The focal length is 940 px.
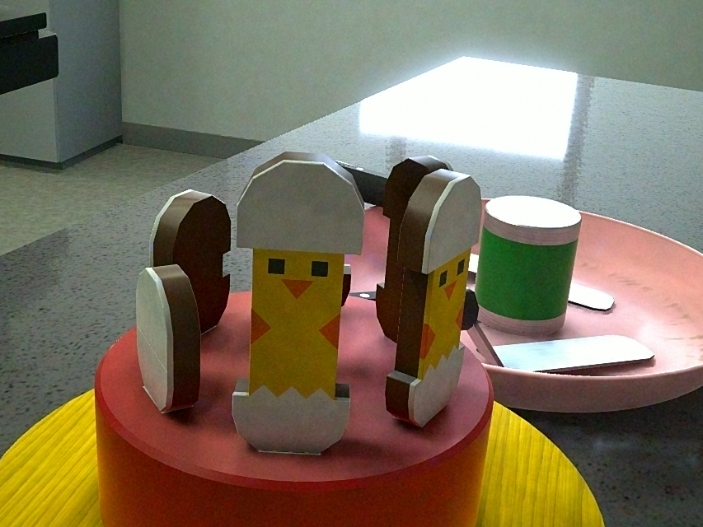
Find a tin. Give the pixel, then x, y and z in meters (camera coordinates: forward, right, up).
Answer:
[513, 245], at (0.450, 0.078, 0.009)

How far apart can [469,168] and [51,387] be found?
1.462 ft

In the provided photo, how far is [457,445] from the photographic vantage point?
0.723ft

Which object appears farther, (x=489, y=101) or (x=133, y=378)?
(x=489, y=101)

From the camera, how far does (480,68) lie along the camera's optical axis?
3.927 ft

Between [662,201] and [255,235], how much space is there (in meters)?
0.590

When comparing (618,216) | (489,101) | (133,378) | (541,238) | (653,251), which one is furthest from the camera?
(489,101)

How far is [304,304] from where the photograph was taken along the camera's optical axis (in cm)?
19.8

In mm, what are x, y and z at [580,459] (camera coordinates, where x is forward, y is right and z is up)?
(382, 94, -80)

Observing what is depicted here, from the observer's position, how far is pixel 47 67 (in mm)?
700

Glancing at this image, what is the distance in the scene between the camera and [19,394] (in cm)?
40.0

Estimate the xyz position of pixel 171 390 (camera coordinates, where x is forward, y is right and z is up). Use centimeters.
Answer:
(21.6, -4.1, -2.9)

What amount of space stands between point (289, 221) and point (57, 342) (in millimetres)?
287

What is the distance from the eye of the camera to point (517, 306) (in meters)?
0.460

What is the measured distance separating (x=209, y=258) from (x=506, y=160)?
22.54 inches

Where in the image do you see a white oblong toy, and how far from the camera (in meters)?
(169, 357), 0.213 meters

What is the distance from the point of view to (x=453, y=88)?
106.8 centimetres

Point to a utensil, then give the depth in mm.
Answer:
(525, 353), 441 mm

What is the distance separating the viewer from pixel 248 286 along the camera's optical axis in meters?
0.519

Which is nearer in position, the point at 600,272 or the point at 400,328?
the point at 400,328
